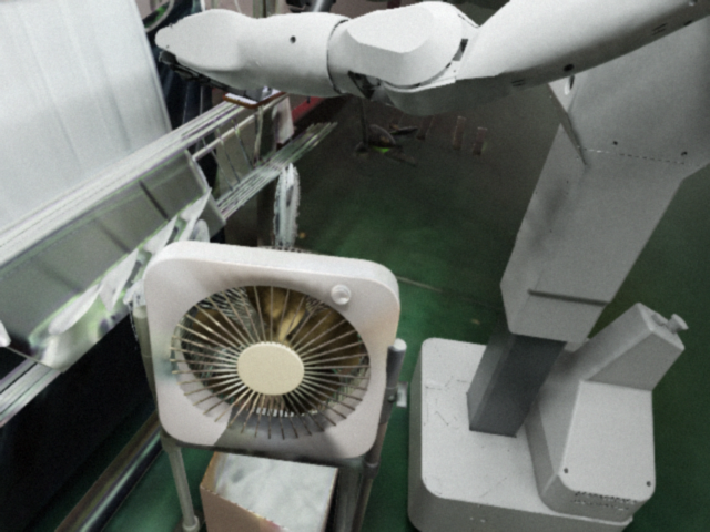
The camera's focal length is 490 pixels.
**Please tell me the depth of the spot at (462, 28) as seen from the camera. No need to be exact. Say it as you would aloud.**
fifty-four centimetres

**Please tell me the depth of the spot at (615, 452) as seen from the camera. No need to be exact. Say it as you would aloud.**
one hundred nine centimetres

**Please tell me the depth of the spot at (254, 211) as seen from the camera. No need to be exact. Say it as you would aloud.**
two hundred thirty-seven centimetres

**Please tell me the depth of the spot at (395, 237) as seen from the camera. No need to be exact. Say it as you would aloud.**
two hundred thirty-two centimetres

